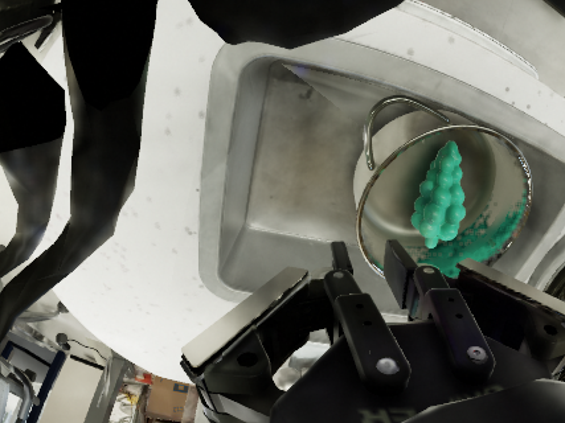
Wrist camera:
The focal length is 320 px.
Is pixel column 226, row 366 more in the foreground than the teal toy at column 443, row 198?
yes

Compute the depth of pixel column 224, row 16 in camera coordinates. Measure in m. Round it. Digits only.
0.02

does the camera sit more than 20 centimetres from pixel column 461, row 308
no

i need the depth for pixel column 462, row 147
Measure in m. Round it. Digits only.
0.22

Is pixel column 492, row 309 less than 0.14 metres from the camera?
yes

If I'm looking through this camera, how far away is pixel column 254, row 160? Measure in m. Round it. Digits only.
0.24

